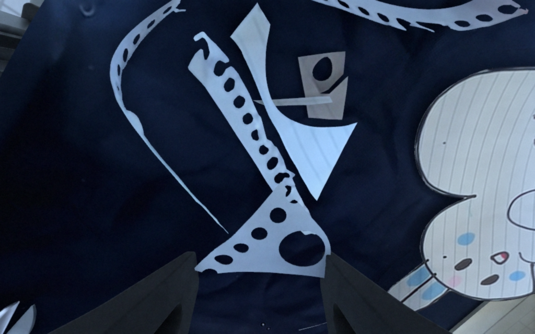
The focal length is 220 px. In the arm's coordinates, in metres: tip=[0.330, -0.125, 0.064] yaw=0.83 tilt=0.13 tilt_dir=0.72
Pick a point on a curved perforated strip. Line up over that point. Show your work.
Curved perforated strip: at (448, 18)
Spot straight below the gripper: (249, 192)
Gap right in the picture ≈ 0.092 m
Gap up in the picture ≈ 0.088 m
Picture right, in the arm's axes = (cos(yaw), sin(yaw)) = (cos(0.83), sin(0.83)) = (0.675, 0.738)
Picture up, in the arm's axes = (-sin(yaw), cos(yaw)) = (-0.738, 0.675)
Move = gap right * picture right + gap up * picture up = 0.092 * (0.675, 0.738) + 0.088 * (-0.738, 0.675) = (-0.003, 0.127) m
Target = tip + move = (0.330, -0.125) + (-0.003, 0.127) = (0.327, 0.002) m
Length of the move = sqrt((-0.003)^2 + 0.127^2) = 0.127 m
Lined up to begin with (within 0.02 m)? 0.127 >= 0.02, so no
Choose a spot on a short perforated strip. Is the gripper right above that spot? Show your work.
Short perforated strip: at (244, 131)
Spot straight below the gripper: (249, 192)
Gap right in the picture ≈ -0.002 m
Gap up in the picture ≈ 0.038 m
Picture right, in the arm's axes = (cos(yaw), sin(yaw)) = (cos(0.83), sin(0.83)) = (0.675, 0.738)
Picture up, in the arm's axes = (-sin(yaw), cos(yaw)) = (-0.738, 0.675)
Move = gap right * picture right + gap up * picture up = -0.002 * (0.675, 0.738) + 0.038 * (-0.738, 0.675) = (-0.029, 0.024) m
Target = tip + move = (0.330, -0.125) + (-0.029, 0.024) = (0.301, -0.101) m
Length of the move = sqrt((-0.029)^2 + 0.024^2) = 0.038 m
Lined up (within 0.02 m)? 0.038 >= 0.02, so no
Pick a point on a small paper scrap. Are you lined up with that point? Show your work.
Small paper scrap: at (315, 91)
Spot straight below the gripper: (249, 192)
Gap right in the picture ≈ 0.034 m
Gap up in the picture ≈ 0.057 m
Picture right, in the arm's axes = (cos(yaw), sin(yaw)) = (cos(0.83), sin(0.83)) = (0.675, 0.738)
Picture up, in the arm's axes = (-sin(yaw), cos(yaw)) = (-0.738, 0.675)
Move = gap right * picture right + gap up * picture up = 0.034 * (0.675, 0.738) + 0.057 * (-0.738, 0.675) = (-0.019, 0.064) m
Target = tip + move = (0.330, -0.125) + (-0.019, 0.064) = (0.311, -0.061) m
Length of the move = sqrt((-0.019)^2 + 0.064^2) = 0.067 m
Lined up (within 0.02 m)? 0.067 >= 0.02, so no
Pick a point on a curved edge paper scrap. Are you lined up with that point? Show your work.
Curved edge paper scrap: at (307, 145)
Spot straight below the gripper: (249, 192)
Gap right in the picture ≈ 0.032 m
Gap up in the picture ≈ 0.028 m
Picture right, in the arm's axes = (cos(yaw), sin(yaw)) = (cos(0.83), sin(0.83)) = (0.675, 0.738)
Picture up, in the arm's axes = (-sin(yaw), cos(yaw)) = (-0.738, 0.675)
Move = gap right * picture right + gap up * picture up = 0.032 * (0.675, 0.738) + 0.028 * (-0.738, 0.675) = (0.001, 0.043) m
Target = tip + move = (0.330, -0.125) + (0.001, 0.043) = (0.331, -0.082) m
Length of the move = sqrt(0.001^2 + 0.043^2) = 0.043 m
Lined up (within 0.02 m)? 0.043 >= 0.02, so no
